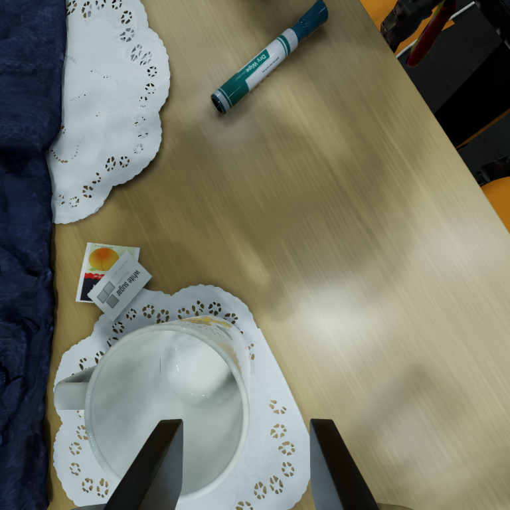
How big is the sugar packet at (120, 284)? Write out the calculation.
Actual size ≈ 5.7 cm
Edges: (99, 308), (139, 263)
Size in pixels = √((139 - 99)² + (308 - 263)²) = 60 px
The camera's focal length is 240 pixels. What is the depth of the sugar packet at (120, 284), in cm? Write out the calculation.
Distance from the camera = focal length × actual size / size in pixels = 240 × 5.7 / 60 = 22.8 cm
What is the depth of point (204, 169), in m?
0.24
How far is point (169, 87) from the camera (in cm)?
23.9
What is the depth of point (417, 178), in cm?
21.7
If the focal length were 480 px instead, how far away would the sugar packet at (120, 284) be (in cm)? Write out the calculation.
Distance from the camera = focal length × actual size / size in pixels = 480 × 5.7 / 60 = 45.6 cm
